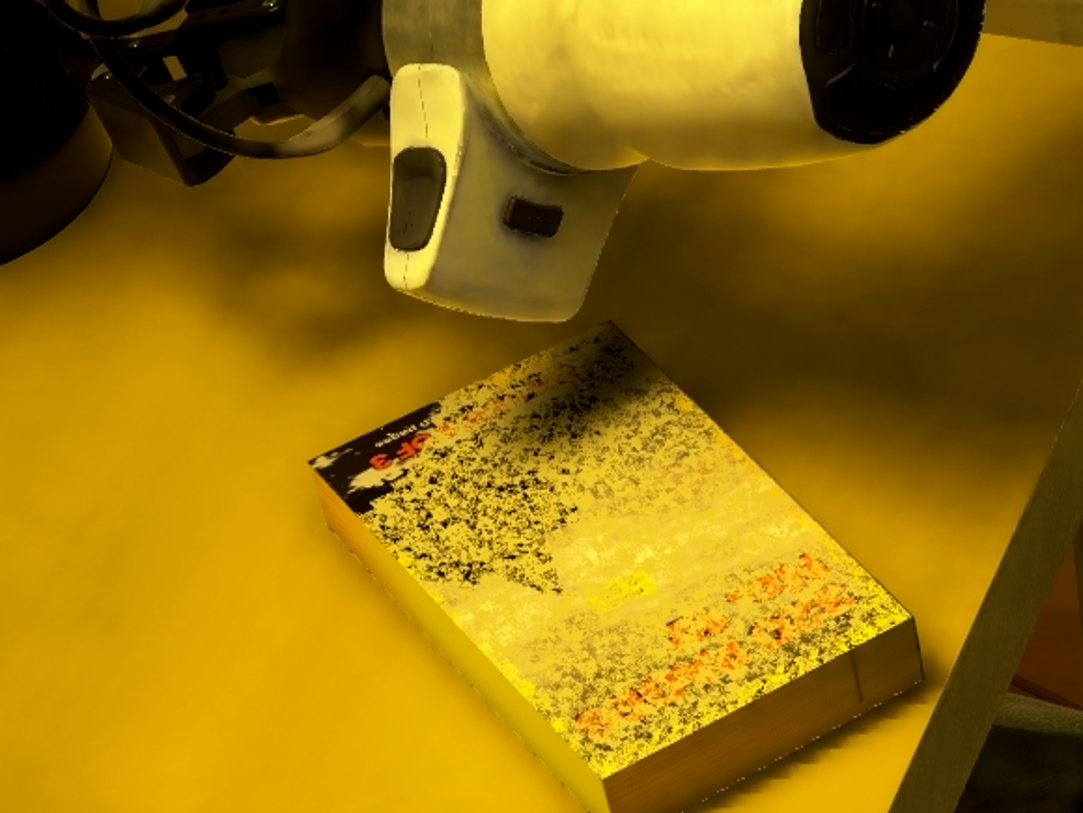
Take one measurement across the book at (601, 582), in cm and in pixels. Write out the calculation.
True size ≈ 11.2 cm
Edges: (479, 695), (746, 450)
Size in the image = √((746 − 479)² + (695 − 450)²) = 362 px
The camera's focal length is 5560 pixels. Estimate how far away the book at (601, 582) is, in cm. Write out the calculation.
Depth = focal length × true size / size in the image = 5560 × 11.2 / 362 = 172.0 cm
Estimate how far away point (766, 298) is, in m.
1.774
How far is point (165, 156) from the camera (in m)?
1.691
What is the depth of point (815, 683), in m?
1.617
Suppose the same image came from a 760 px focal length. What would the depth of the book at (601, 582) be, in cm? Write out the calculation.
Depth = focal length × true size / size in the image = 760 × 11.2 / 362 = 23.5 cm
